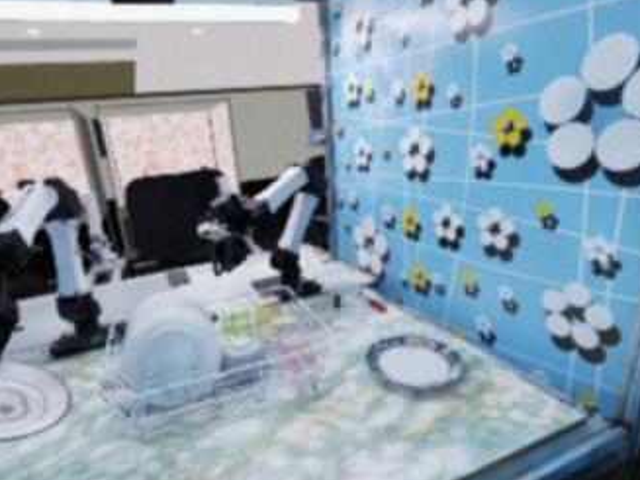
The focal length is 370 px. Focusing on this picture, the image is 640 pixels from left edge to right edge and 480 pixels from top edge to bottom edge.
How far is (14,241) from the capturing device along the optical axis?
0.65 metres

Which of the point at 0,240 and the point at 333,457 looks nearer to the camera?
the point at 333,457

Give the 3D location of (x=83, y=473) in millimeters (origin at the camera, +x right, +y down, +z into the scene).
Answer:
(-398, 388, 544)

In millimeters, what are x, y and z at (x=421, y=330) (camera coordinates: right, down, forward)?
(243, 236, 969)

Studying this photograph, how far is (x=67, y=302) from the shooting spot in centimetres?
85.8

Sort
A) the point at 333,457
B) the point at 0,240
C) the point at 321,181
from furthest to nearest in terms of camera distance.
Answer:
1. the point at 321,181
2. the point at 0,240
3. the point at 333,457

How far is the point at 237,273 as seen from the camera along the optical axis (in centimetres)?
145.1

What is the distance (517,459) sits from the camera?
1.973 feet

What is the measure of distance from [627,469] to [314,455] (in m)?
0.56

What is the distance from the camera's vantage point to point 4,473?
540mm

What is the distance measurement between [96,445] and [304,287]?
74.2 cm

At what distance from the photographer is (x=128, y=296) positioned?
1264 millimetres

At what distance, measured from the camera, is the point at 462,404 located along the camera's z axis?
27.56 inches

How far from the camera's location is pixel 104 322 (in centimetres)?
107.1

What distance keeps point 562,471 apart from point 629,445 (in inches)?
6.08

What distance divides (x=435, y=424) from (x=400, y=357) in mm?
196

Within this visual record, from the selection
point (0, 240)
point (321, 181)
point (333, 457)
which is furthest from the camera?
point (321, 181)

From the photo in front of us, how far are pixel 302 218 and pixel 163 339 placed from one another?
0.60m

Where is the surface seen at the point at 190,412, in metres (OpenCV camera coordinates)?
(-0.264, 0.343, 0.682)

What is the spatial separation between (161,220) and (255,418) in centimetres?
200.8

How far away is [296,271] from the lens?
115.5 centimetres

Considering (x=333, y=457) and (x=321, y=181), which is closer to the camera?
(x=333, y=457)
